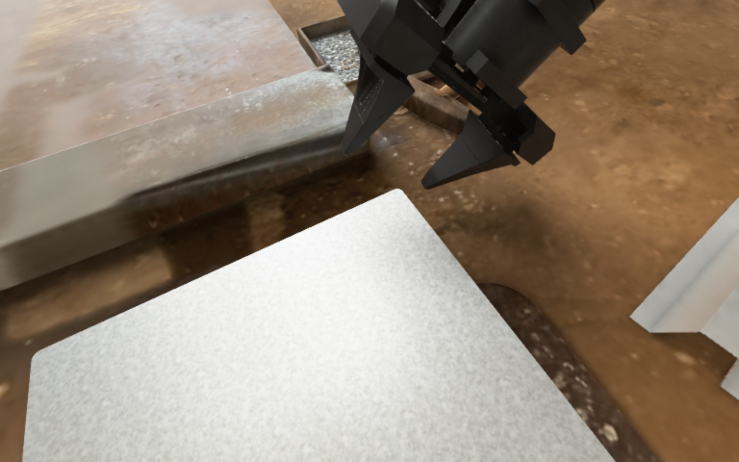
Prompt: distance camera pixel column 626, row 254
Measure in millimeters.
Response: Close to 283 mm.

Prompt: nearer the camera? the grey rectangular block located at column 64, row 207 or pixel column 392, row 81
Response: That would be pixel column 392, row 81.

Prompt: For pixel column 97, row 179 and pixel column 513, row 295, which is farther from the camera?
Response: That's pixel column 97, row 179.

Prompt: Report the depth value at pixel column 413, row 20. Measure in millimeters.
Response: Somewhere near 160 mm.

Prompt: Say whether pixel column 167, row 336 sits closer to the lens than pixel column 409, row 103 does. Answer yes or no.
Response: Yes

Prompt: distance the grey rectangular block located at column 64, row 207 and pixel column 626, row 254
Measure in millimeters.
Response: 497 mm or so.

